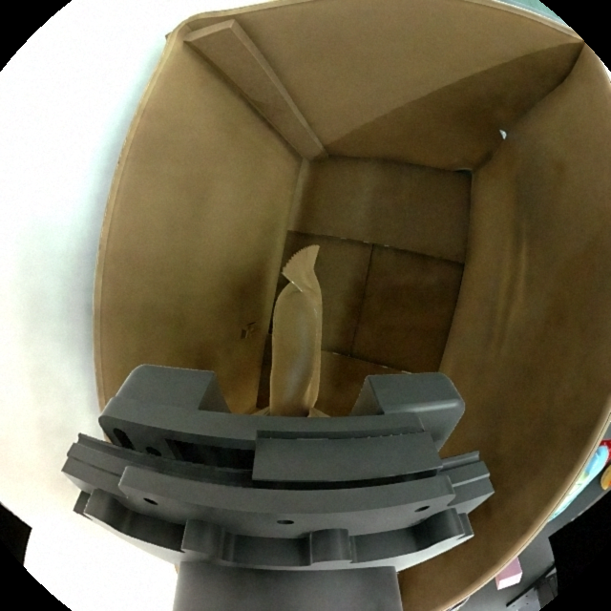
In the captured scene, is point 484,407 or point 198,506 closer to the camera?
point 198,506

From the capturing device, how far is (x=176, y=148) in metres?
0.101

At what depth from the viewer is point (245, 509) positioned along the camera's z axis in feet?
0.084

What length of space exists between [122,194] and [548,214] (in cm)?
18.4

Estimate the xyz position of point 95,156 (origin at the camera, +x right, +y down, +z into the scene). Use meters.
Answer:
(-0.092, -0.066, 0.077)

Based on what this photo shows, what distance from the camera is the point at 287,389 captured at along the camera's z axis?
0.392 feet

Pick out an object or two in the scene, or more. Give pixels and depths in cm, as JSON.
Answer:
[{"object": "brown long snack packet", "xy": [286, 373], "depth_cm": 12.0}]

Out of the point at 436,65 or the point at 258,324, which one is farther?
the point at 258,324

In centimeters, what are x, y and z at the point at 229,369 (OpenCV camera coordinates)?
(-6.0, 5.1, 19.8)

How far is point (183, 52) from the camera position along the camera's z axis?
7.7cm

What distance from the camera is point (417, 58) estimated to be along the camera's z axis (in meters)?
0.077

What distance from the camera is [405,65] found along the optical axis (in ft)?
0.277

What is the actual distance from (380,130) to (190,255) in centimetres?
15.7

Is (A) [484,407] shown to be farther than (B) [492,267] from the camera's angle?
No

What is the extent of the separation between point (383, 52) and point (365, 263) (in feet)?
0.558

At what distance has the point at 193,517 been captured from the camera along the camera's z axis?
29 mm

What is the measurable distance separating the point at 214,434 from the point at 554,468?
9.2 cm

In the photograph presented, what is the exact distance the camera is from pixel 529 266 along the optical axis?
0.312ft
